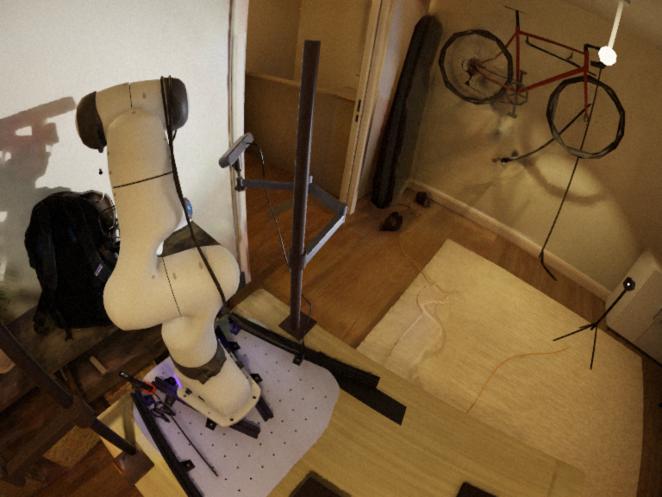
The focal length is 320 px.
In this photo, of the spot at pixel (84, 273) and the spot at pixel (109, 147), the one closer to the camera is the spot at pixel (109, 147).
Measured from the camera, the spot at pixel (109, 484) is 1.005 metres away.
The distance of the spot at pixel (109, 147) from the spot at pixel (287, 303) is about 1.801 metres.
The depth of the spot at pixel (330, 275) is 2.348 metres.
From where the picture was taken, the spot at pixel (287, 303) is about 2.101 metres away.
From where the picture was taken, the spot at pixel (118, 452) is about 0.542 metres away.
